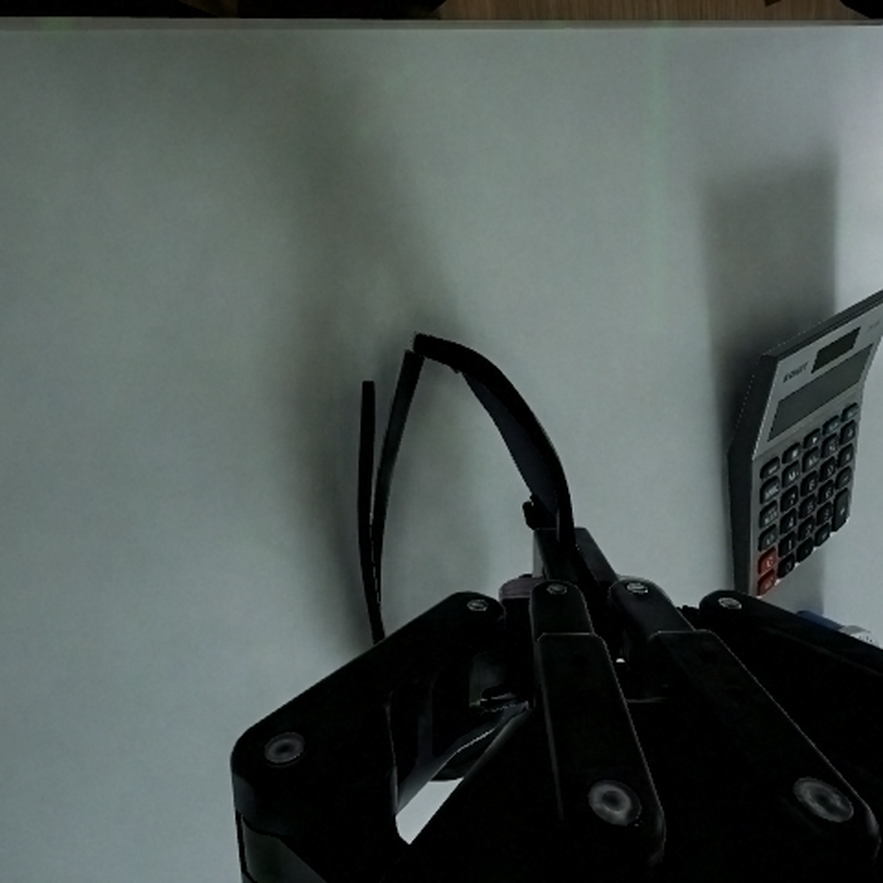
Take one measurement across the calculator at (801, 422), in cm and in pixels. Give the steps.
Real size ≈ 13.9 cm
Opposite edges: (764, 593), (824, 320)
Apparent size = √((824 - 764)² + (593 - 320)²) = 280 px
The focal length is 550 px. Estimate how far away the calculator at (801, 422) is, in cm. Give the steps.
Depth = focal length × real size / apparent size = 550 × 13.9 / 280 = 27.3 cm
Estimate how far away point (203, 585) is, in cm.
14.4
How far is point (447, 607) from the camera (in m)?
0.114
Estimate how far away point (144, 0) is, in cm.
57.7
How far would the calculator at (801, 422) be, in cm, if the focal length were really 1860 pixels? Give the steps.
Depth = focal length × real size / apparent size = 1860 × 13.9 / 280 = 92.3 cm
